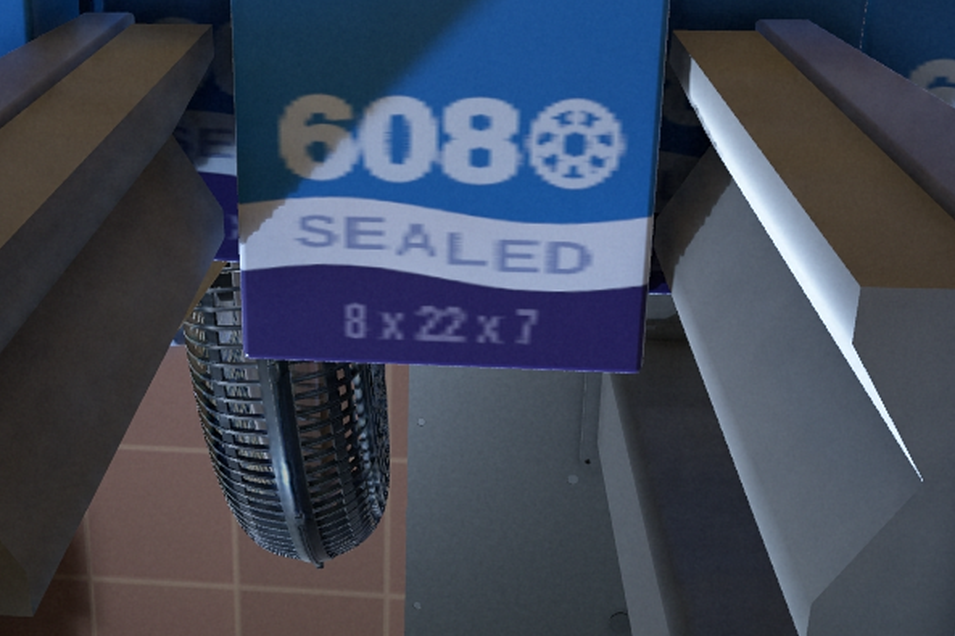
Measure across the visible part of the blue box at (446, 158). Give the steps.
True size ≈ 3.6 cm
Opposite edges: (237, 155), (656, 163)
Apparent size = √((656 - 237)² + (163 - 155)²) = 419 px
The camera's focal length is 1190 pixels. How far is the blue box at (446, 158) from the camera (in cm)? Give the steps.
Depth = focal length · true size / apparent size = 1190 · 3.6 / 419 = 10.2 cm
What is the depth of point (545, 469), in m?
1.360
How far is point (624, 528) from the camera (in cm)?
108.0
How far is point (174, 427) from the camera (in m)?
1.867
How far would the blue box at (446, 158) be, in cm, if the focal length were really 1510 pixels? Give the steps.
Depth = focal length · true size / apparent size = 1510 · 3.6 / 419 = 13.0 cm
